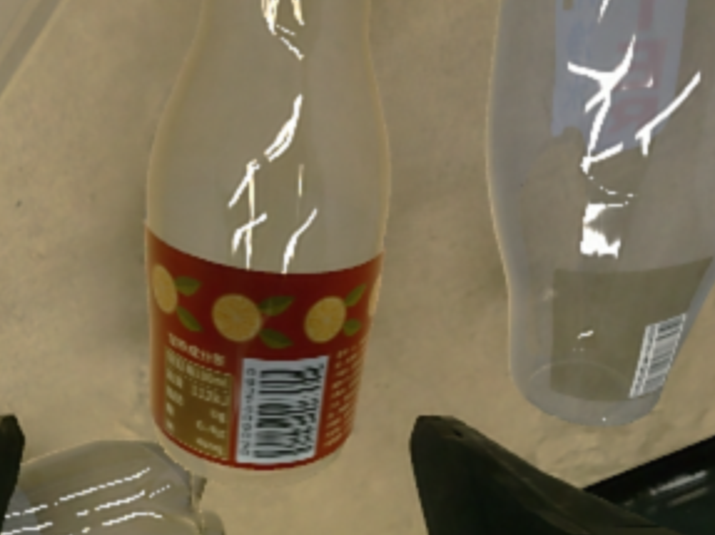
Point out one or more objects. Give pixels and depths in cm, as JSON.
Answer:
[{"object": "clear plastic bottle", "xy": [646, 83], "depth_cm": 14.0}]

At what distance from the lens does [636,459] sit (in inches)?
10.68

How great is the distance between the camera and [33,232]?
176mm

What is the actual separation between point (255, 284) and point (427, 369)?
0.109 meters

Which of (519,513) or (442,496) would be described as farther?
(442,496)

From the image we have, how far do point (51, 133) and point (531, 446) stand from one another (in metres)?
0.204

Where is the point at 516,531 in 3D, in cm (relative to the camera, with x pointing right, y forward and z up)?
(2.4, 9.8, -4.0)

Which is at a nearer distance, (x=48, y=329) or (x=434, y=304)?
(x=48, y=329)

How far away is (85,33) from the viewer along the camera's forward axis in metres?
0.158

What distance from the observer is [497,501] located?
10.5 centimetres

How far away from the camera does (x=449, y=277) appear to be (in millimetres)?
214

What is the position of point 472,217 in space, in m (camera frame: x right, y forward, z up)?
(0.035, 0.207, 0.015)

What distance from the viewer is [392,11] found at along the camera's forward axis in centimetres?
17.5

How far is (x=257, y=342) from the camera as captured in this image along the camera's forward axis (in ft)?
0.459

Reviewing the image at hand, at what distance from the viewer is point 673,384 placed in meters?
0.257

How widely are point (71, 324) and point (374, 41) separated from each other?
4.82 inches

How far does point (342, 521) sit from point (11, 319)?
14.7 cm

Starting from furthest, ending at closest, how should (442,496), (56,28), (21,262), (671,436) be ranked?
(671,436) → (21,262) → (56,28) → (442,496)
